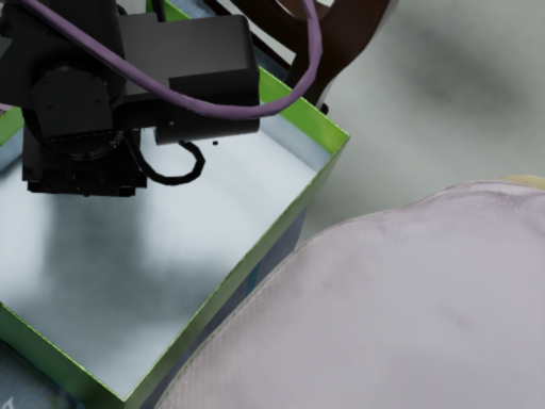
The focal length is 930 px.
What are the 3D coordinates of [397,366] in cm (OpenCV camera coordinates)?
(8.6, 11.1, 63.6)

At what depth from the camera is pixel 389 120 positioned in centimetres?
132.4

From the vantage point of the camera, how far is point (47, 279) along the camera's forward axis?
694 millimetres

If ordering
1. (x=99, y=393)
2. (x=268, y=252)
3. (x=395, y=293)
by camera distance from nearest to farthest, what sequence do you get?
(x=99, y=393)
(x=395, y=293)
(x=268, y=252)

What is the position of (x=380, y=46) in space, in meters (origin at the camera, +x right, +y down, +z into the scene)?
(0.160, -0.234, 1.379)

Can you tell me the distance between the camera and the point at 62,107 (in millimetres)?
447

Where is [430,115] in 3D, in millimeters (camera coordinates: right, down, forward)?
(228, -128, 1341)

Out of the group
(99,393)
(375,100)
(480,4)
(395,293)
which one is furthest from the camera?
(480,4)

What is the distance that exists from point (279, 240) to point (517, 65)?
682 mm

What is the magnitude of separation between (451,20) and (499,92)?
0.451 ft

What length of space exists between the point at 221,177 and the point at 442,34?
2.452 feet

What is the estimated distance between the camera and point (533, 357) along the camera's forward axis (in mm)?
658

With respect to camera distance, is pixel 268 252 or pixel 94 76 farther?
pixel 268 252

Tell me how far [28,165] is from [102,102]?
0.16 meters

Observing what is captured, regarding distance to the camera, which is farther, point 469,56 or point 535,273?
point 469,56

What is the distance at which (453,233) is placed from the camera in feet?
2.26

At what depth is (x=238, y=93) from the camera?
506 mm

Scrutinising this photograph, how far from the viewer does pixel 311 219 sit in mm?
1234

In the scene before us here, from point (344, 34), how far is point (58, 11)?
0.34m

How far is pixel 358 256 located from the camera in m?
0.67

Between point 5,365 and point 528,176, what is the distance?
1.367 feet

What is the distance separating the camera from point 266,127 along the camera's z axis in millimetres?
785

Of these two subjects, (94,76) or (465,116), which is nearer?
(94,76)
